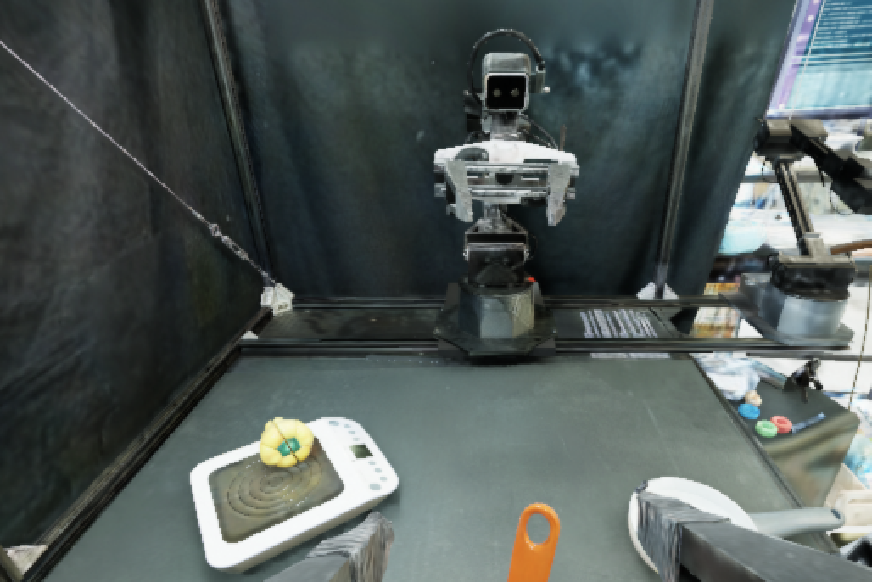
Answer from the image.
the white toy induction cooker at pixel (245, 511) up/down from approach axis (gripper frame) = 201 mm down.
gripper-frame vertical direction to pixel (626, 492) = Down.
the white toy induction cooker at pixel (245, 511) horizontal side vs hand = Left.
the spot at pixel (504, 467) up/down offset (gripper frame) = 213 mm down.
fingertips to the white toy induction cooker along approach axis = 282 mm.
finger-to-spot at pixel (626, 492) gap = 427 mm.
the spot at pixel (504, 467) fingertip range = 431 mm.
